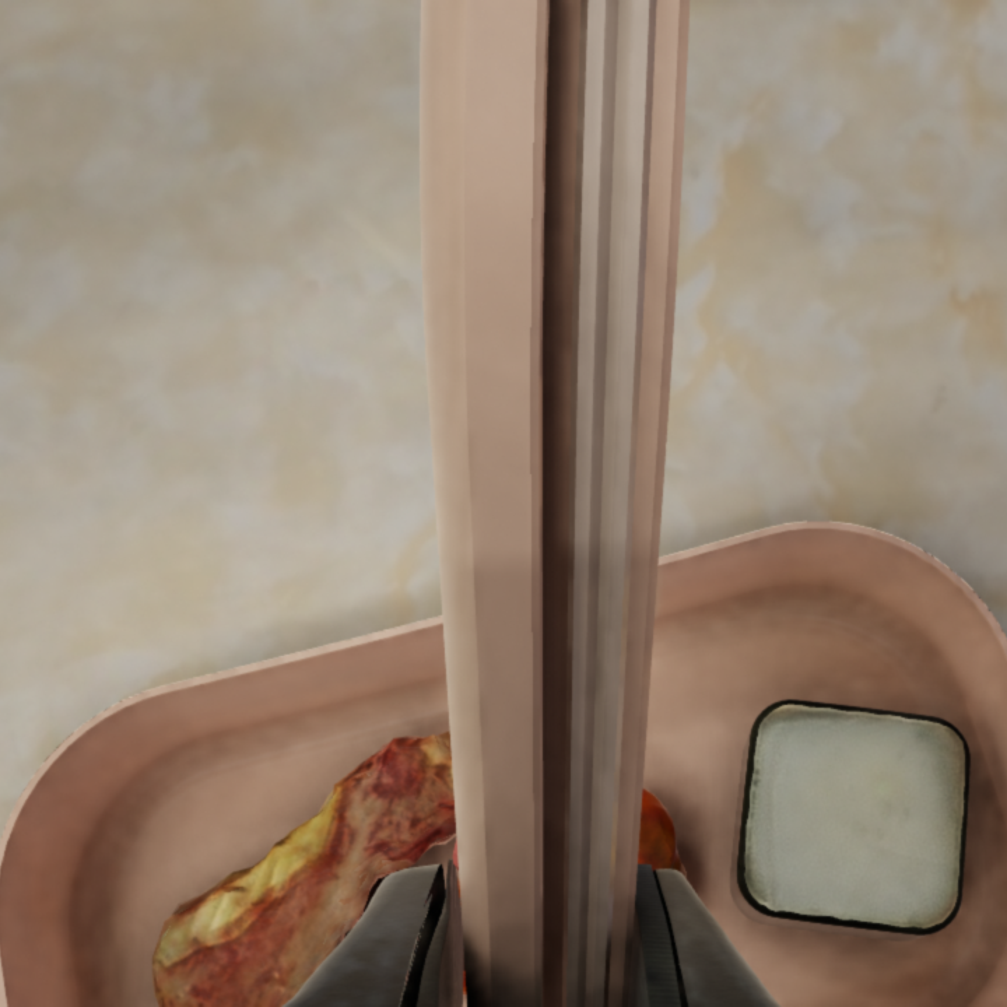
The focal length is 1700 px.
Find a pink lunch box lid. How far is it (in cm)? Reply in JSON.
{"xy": [569, 490], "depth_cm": 9.1}
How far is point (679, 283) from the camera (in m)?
0.385
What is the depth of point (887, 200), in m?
0.392
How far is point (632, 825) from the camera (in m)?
0.113
